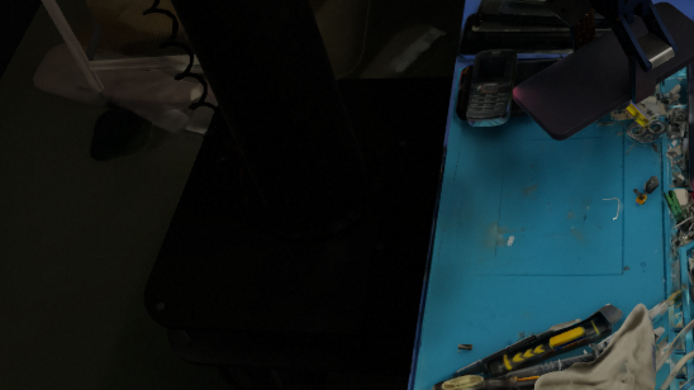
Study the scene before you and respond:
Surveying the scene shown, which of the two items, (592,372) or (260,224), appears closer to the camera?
(592,372)

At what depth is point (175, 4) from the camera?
1.254 m

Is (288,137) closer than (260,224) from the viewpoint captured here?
Yes

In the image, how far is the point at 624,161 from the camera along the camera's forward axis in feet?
3.272

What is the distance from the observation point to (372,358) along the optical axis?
1483mm

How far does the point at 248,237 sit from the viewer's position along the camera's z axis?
61.24 inches

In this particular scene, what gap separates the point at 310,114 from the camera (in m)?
1.371

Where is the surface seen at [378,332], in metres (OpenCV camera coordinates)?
(0.041, 0.181, 1.393)

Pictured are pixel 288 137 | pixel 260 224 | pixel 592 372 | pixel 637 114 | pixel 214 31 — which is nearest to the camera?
pixel 592 372

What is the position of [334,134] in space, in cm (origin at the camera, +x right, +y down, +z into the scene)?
(-1.6, -8.1, 142.5)

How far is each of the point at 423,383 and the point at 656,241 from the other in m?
0.244

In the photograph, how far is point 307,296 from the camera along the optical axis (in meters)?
1.459

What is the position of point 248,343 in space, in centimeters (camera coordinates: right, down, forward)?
(-14.2, 21.7, 155.2)

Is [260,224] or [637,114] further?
[260,224]

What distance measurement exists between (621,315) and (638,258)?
0.065 m

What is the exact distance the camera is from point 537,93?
0.907 metres

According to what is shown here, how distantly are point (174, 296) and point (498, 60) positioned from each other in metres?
0.652

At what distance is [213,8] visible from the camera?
1220 mm

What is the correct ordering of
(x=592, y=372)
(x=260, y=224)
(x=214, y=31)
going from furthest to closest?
(x=260, y=224), (x=214, y=31), (x=592, y=372)

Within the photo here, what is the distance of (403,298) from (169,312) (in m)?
0.336

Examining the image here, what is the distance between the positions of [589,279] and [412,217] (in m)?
0.599

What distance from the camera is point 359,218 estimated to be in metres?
1.515

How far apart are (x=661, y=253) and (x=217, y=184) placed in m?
0.869
